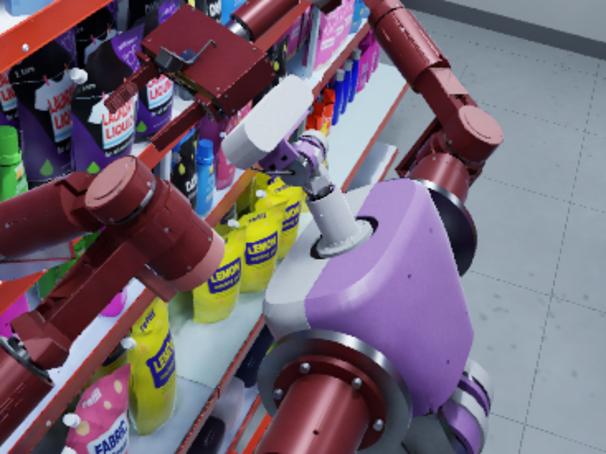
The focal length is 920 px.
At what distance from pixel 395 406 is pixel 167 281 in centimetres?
37.1

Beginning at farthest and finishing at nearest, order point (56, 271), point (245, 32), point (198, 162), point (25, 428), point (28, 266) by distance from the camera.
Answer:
point (198, 162)
point (56, 271)
point (25, 428)
point (245, 32)
point (28, 266)

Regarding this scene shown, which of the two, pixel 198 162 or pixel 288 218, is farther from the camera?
pixel 288 218

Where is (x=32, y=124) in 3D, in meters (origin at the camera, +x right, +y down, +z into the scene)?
(-0.387, -0.147, 1.338)

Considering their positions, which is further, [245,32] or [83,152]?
[83,152]

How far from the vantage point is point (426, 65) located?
140.7 centimetres

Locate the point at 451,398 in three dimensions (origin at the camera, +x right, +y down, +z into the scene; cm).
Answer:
(18.8, 21.7, 116.4)

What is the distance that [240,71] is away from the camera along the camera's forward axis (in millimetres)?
1107

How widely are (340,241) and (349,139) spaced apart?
187.3 centimetres

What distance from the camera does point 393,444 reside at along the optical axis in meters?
1.01

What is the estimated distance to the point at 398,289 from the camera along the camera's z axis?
101.3 centimetres

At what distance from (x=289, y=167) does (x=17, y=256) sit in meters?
0.38

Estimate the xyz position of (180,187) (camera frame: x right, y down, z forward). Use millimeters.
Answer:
(-233, -76, 1773)

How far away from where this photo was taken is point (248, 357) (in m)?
2.42

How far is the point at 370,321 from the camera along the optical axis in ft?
3.24

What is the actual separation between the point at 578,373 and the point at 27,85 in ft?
6.49

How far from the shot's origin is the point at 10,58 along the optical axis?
1.06m

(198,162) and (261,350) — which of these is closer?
(198,162)

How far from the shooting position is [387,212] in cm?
110.9

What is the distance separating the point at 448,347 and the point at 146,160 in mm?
636

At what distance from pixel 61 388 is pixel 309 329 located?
0.65m

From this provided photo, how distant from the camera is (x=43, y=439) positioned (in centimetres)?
183.5

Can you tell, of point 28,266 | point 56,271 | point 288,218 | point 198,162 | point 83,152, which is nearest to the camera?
point 28,266
